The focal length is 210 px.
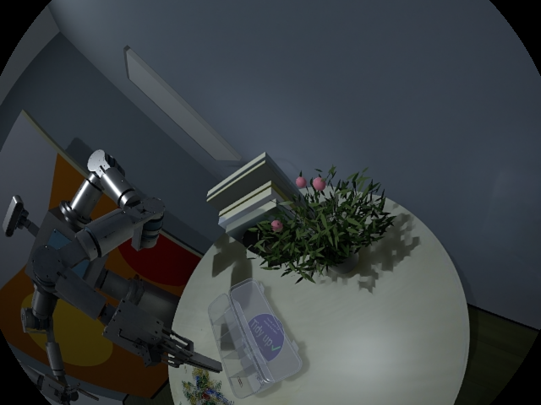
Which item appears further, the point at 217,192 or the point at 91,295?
the point at 217,192

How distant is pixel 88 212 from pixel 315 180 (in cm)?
74.8

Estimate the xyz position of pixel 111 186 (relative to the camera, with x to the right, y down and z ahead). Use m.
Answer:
(-0.461, -0.045, 0.470)

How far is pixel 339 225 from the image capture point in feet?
0.860

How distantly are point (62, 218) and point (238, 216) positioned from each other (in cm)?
64.2

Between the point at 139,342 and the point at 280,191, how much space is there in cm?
38.7

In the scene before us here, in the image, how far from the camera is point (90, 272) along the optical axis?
0.488 metres

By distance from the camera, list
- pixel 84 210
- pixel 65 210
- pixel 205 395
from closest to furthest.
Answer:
1. pixel 205 395
2. pixel 65 210
3. pixel 84 210

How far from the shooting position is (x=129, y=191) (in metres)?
0.484

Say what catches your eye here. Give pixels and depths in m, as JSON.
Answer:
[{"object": "clear organizer box", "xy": [248, 319], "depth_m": 0.430}, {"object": "book", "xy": [232, 206], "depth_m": 0.441}]

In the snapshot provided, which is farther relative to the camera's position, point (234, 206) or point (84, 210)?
point (84, 210)

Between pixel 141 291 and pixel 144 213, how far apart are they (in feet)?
1.431

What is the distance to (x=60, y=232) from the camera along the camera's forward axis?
16.42 inches

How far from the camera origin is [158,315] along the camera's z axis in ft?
2.198

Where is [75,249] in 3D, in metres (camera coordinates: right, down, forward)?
(-0.357, 0.086, 0.250)

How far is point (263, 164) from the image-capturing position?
1.250 ft

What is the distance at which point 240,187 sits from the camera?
1.375 feet

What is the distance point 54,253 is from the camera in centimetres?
18.9
